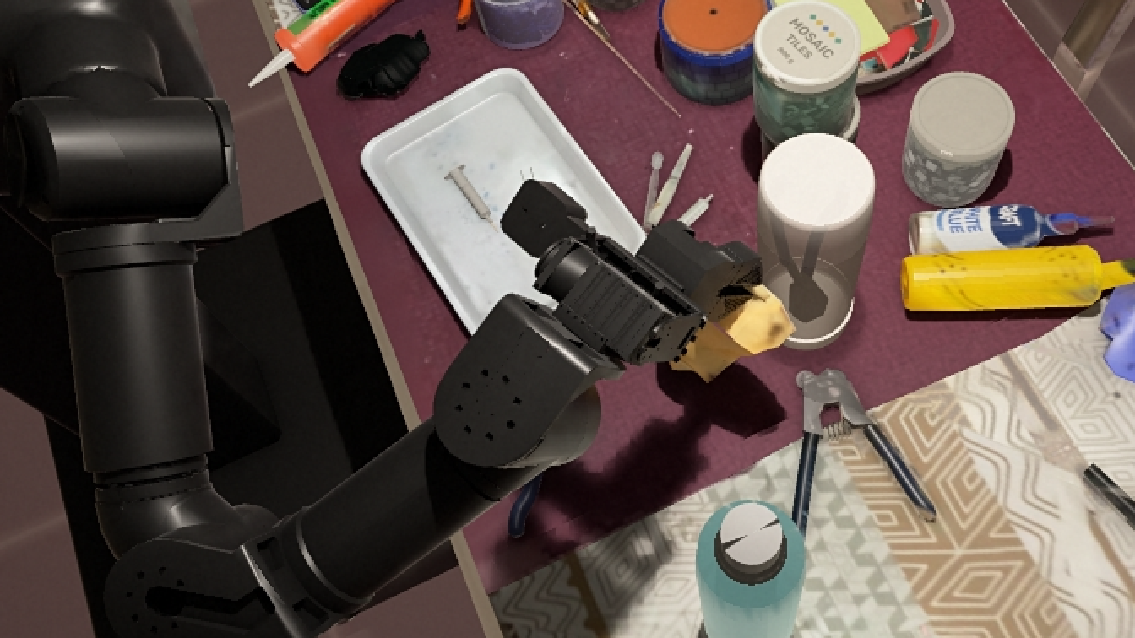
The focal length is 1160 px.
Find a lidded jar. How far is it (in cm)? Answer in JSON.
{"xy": [933, 176], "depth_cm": 120.5}
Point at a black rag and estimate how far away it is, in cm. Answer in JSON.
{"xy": [391, 56], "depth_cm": 136.8}
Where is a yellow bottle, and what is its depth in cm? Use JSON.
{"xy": [968, 287], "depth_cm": 115.4}
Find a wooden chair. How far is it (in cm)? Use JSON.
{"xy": [1078, 56], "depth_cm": 137.0}
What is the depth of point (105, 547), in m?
1.602
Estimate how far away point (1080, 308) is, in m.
1.195
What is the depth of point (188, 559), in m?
0.746
